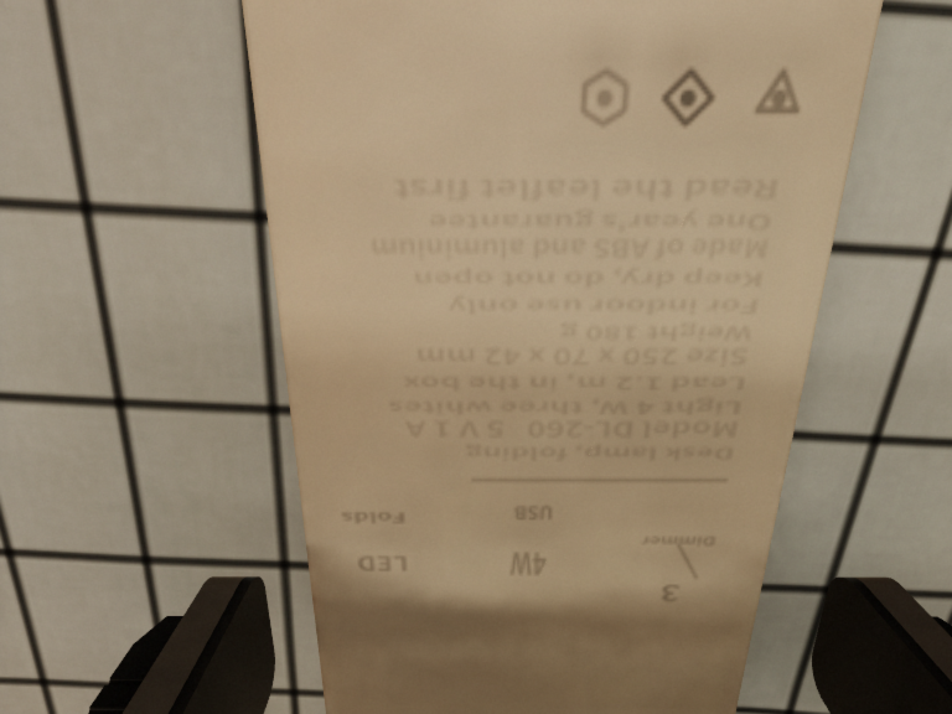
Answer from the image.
Along the gripper's pointing direction, would the spot at [150, 19] lie beyond a 4 inches advance? No.
sideways + vertical offset from gripper axis to the spot at [203, 237]
(in inches) Jog 2.8 inches to the left and 2.0 inches up.
For alignment with the spot at [150, 19], would you move the gripper left or right? Easy: left.
Alignment to the spot at [84, 218], two components please: lateral and vertical. (in inches) Move the gripper 3.9 inches to the left and 2.1 inches up.
What is the vertical displacement of the spot at [150, 19] from the gripper axis in the end effector's frame? (in inches) You need 3.7 inches up.
How far must the end effector move forward until its tips are level with the spot at [84, 218]? (in inches) Still 2.2 inches.
Would a 1 inch advance of the TCP along its approach vector fall short of the spot at [203, 237]? Yes.
